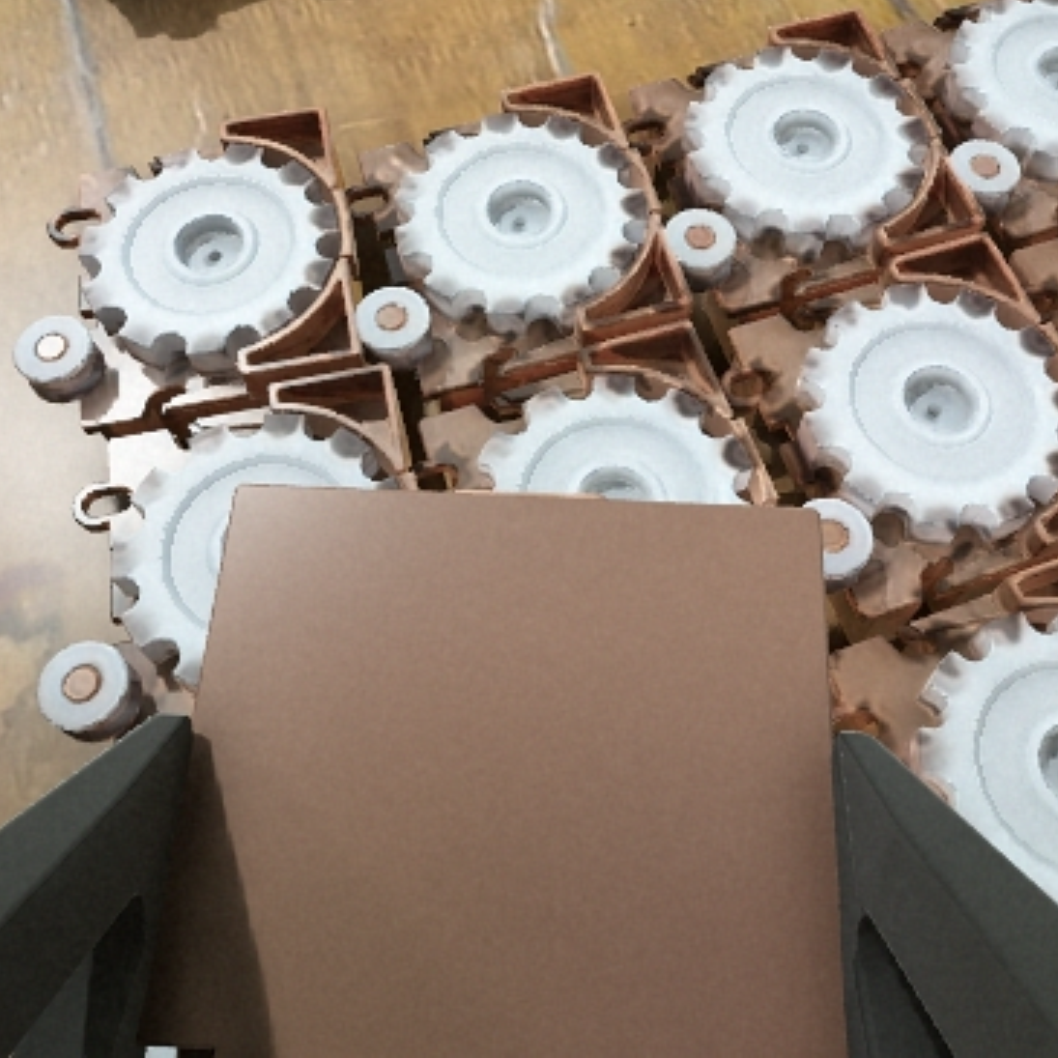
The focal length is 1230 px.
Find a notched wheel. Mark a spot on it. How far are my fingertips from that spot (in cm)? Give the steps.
Where the fingertips would meet: pixel (508, 779), depth ≈ 11.0 cm
Notched wheel: pixel (218, 253), depth ≈ 22.5 cm
Forward = object depth - fingertip depth = 22.5 - 11.0 = 11.5 cm
Right of the fingertips ≈ -5.9 cm
Down from the fingertips ≈ -5.7 cm
Total distance = sqrt(forward^2 + right^2 + down^2) = sqrt(11.5^2 + (-5.9)^2 + (-5.7)^2) = 14.1 cm
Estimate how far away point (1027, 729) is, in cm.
17.8
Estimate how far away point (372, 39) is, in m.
0.285
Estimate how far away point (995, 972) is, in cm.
7.1
